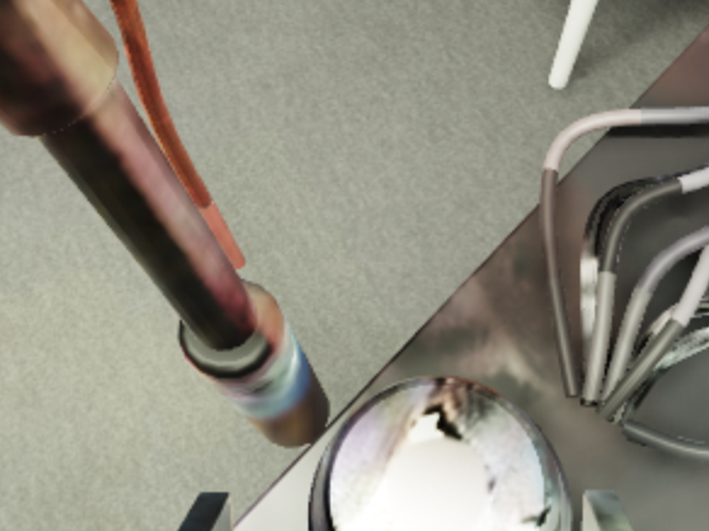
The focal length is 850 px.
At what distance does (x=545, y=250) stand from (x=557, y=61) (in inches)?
44.09

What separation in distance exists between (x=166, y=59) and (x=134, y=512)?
735 mm

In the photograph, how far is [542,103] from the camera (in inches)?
53.54

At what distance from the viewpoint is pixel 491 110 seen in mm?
1363

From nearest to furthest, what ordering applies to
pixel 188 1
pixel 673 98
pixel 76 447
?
1. pixel 673 98
2. pixel 76 447
3. pixel 188 1

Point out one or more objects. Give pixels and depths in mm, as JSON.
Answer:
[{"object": "metallic cup", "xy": [467, 481], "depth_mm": 207}]

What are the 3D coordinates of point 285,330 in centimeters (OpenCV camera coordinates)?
(-1.9, 1.9, 24.5)

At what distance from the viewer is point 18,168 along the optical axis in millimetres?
1397

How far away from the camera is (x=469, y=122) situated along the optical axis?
1358mm

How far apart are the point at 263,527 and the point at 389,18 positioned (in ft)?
4.240

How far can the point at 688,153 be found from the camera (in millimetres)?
292

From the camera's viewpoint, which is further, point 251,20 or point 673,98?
point 251,20

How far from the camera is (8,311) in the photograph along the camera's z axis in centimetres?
130.2

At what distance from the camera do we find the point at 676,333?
0.822 ft

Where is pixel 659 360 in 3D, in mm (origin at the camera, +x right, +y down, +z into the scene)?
(93, 29, 251)

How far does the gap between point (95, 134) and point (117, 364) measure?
1.141 m

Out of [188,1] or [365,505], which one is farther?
[188,1]

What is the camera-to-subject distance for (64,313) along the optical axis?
1.292 metres
